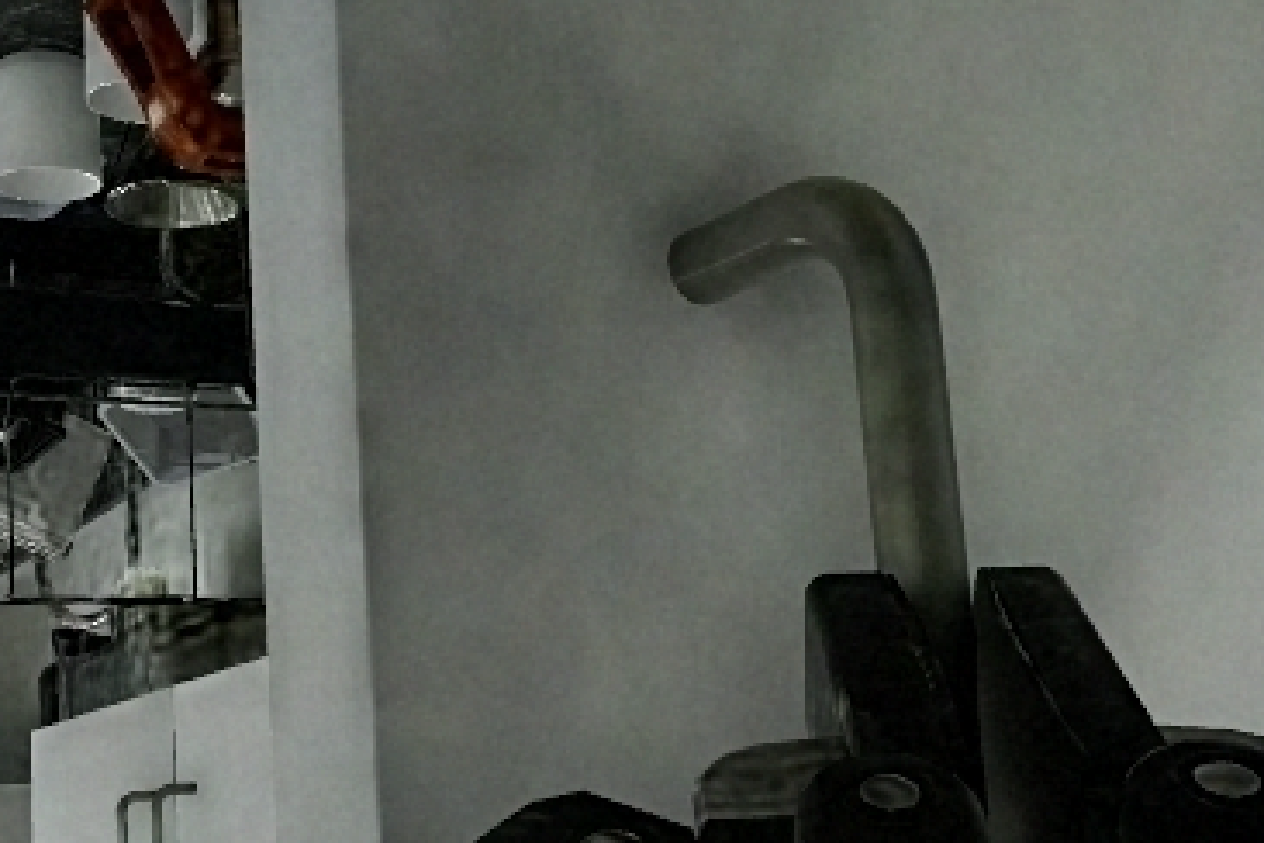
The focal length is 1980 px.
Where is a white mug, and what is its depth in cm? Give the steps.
Position in the image: (50, 164)
Edges: (46, 48), (46, 199)
Size in the image = 199 - 48 = 151 px
True size: about 11.5 cm
Depth = focal length * true size / size in the image = 1980 * 11.5 / 151 = 150.8 cm
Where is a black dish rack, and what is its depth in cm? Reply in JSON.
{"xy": [74, 312], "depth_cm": 177.3}
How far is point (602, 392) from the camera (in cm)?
18.8
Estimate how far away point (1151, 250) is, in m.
0.242
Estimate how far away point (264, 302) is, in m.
0.187
